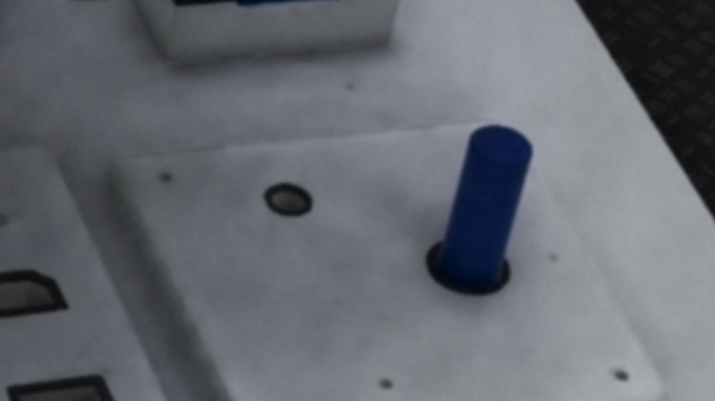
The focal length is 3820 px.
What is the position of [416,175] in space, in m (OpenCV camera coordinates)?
(0.015, -0.006, 0.994)

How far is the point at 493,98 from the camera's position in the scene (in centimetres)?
104.0

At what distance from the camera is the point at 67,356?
918 millimetres

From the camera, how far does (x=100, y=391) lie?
2.988 feet

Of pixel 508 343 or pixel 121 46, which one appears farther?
pixel 121 46

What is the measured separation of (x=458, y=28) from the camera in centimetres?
106.1

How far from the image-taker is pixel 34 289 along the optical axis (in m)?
0.939

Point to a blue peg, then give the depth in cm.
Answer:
(483,254), 95.7 cm

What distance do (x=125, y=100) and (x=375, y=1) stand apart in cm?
7.6

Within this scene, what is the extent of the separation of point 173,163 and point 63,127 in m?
0.035

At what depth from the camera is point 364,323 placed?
94.6cm

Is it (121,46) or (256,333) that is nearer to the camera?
(256,333)

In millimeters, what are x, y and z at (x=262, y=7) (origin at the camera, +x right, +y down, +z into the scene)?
(-25, -52, 1024)

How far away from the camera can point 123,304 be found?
3.113 feet

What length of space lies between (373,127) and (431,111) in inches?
0.76

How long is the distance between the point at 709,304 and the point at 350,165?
0.328ft

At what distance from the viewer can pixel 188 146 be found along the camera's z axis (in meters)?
1.000
